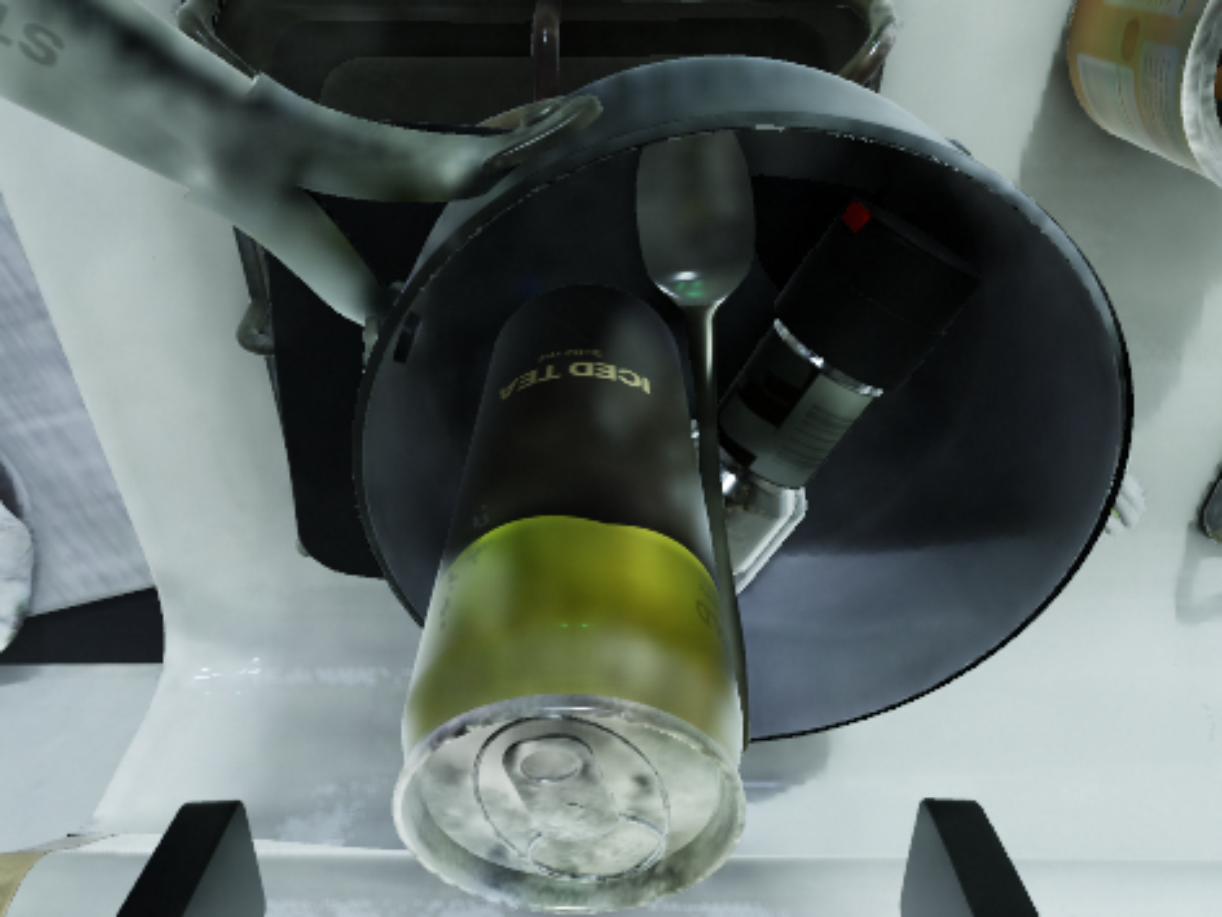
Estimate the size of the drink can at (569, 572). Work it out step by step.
True size ≈ 14.2 cm
Edges: (569, 285), (569, 913)
Apparent size = 913 - 285 = 628 px
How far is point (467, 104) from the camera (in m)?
0.279
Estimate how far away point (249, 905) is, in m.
0.102
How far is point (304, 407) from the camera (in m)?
0.258
